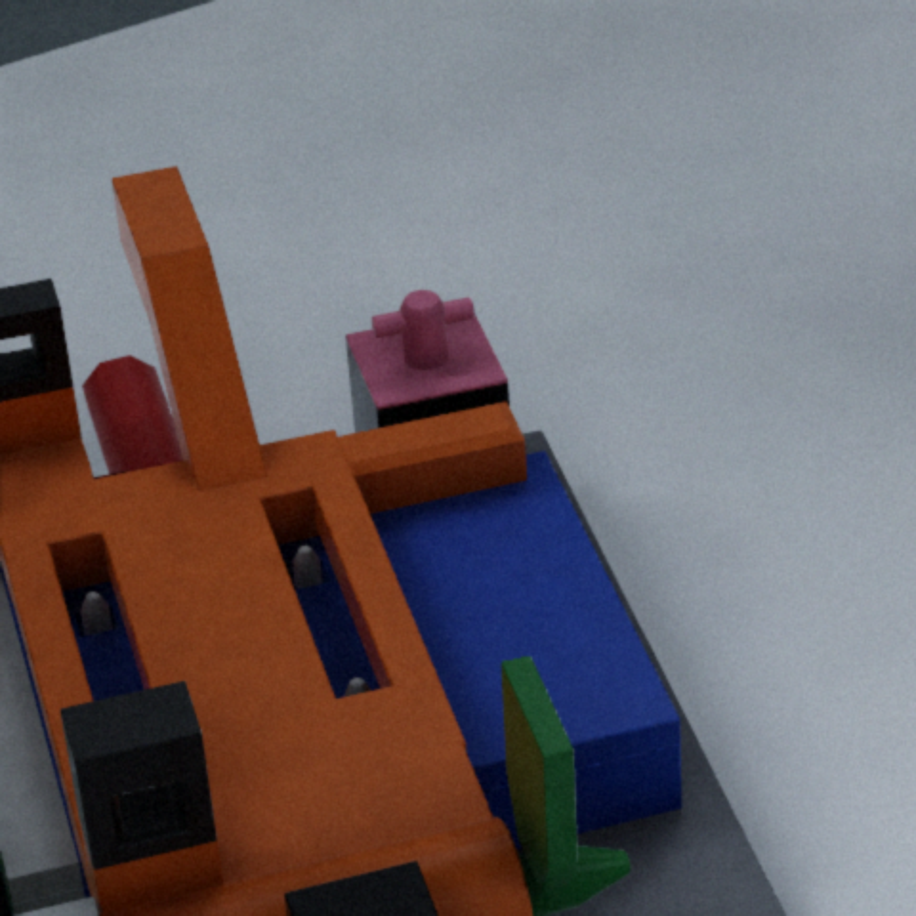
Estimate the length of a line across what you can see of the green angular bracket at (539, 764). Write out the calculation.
Actual span ≈ 3.3 cm
Edges: (535, 666), (546, 889)
Span in the image = √((546 − 535)² + (889 − 666)²) = 223 px
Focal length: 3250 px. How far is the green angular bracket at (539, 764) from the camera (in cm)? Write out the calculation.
Distance = focal length × actual span / span in the image = 3250 × 3.3 / 223 = 48.1 cm
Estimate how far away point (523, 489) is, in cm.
56.9
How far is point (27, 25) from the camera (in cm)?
233.1
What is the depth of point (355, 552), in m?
0.538
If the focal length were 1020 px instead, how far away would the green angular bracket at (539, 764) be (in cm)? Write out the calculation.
Distance = focal length × actual span / span in the image = 1020 × 3.3 / 223 = 15.1 cm
